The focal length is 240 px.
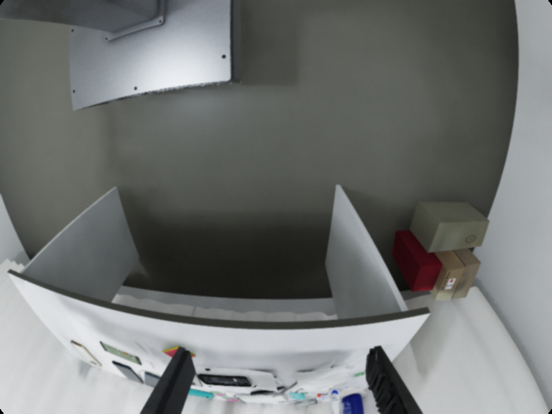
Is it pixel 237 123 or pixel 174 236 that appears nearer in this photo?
pixel 237 123

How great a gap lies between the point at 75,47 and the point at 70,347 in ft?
3.52

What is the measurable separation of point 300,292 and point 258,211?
61.9 cm

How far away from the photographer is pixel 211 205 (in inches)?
43.28

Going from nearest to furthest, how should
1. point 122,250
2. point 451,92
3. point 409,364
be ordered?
point 409,364 < point 451,92 < point 122,250

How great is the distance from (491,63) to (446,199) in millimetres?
834

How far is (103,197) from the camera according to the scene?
0.94m

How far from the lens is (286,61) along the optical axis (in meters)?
0.80

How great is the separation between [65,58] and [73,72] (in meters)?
0.69

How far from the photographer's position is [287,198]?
3.547 ft

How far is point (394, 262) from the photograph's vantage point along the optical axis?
4.194 feet

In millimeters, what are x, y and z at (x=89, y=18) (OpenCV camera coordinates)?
(-377, -382, 256)

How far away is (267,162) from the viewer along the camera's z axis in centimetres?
100.3

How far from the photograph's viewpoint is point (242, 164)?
1.01 m

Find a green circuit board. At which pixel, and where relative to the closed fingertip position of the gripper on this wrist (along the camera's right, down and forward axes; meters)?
(105, 347), offset (-0.513, 0.335, 0.380)

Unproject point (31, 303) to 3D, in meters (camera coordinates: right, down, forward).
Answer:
(-0.850, 0.336, 0.446)

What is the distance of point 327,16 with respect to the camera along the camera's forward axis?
70.4 centimetres

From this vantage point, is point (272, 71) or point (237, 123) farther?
point (237, 123)
